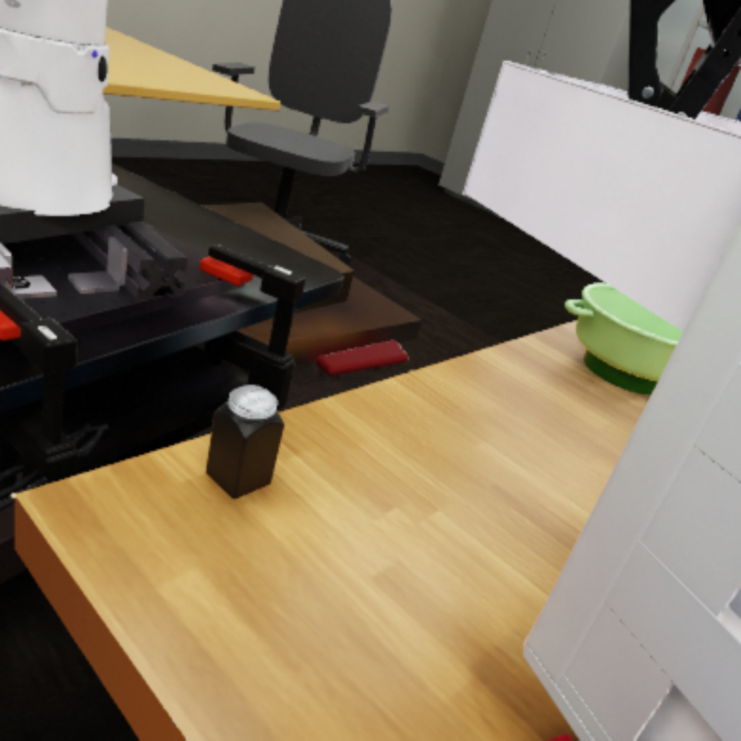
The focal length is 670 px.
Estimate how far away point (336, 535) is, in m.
0.435
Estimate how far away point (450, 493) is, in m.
0.504
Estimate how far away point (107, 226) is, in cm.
65.0
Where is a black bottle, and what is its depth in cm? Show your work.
Position in the image: (235, 465)
Edge pixels: (233, 500), (256, 386)
Size in the image = √((256 − 233)² + (500 − 386)²) = 116 px
Real size ≈ 7.7 cm
Distance from the camera = focal length × real size ÷ size in the image = 670 × 7.7 ÷ 116 = 44.5 cm
